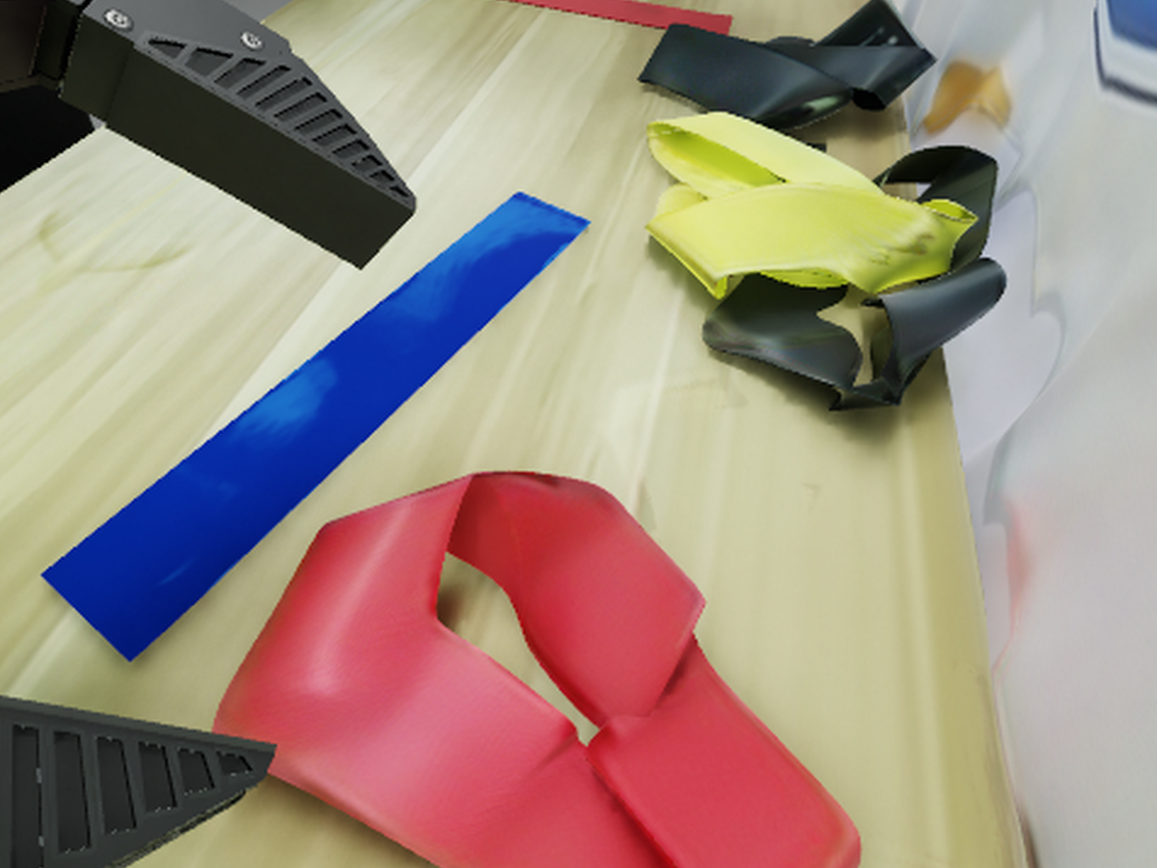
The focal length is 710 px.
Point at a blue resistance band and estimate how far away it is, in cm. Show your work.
Position in the image: (351, 382)
Edge pixels: (85, 618), (550, 204)
Size in the image = √((550 - 85)² + (618 - 204)²) = 623 px
Real size ≈ 28.5 cm
Depth = focal length · real size / size in the image = 710 · 28.5 / 623 = 32.5 cm
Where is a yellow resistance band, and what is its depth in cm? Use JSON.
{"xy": [878, 244], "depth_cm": 33.6}
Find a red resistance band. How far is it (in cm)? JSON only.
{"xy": [601, 857], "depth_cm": 19.1}
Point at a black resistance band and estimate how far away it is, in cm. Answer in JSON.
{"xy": [815, 346], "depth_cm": 33.0}
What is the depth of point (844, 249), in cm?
33.8
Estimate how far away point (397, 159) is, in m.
0.44
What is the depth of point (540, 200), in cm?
40.7
